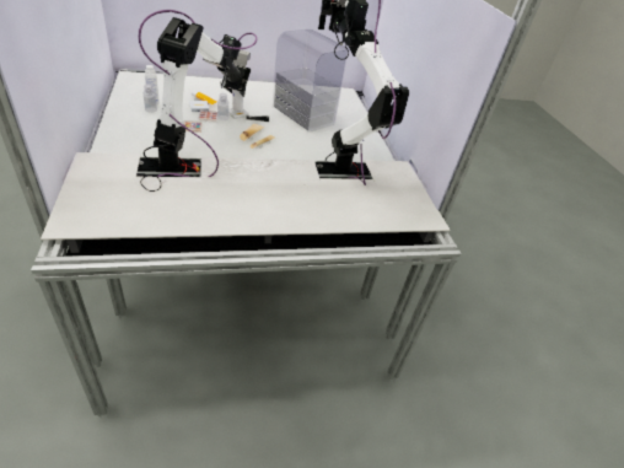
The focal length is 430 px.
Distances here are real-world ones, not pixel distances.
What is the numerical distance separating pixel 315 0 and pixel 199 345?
160.2 cm

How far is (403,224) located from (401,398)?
819mm

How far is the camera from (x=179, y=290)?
6.747 feet

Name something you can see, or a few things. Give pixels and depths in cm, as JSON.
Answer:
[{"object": "translucent makeup organizer box", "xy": [322, 78], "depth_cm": 166.7}]

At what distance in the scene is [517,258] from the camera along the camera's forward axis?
8.369 ft

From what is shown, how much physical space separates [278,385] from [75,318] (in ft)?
2.672

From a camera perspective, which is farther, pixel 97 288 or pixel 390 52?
pixel 97 288

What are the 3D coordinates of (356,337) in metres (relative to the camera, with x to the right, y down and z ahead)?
(0.210, 0.478, 1.977)

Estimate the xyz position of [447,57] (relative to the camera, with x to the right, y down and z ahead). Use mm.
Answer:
(453, -589, 1397)

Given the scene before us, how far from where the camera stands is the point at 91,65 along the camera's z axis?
1.650 m

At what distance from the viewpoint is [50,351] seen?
1754 millimetres

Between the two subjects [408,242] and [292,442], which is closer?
[408,242]

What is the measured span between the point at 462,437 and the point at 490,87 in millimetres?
1325

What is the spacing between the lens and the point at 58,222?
119.6 centimetres

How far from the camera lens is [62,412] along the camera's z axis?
1.588m

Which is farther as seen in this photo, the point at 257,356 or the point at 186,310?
the point at 186,310

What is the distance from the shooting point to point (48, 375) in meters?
1.683

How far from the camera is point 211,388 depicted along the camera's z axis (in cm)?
171.4
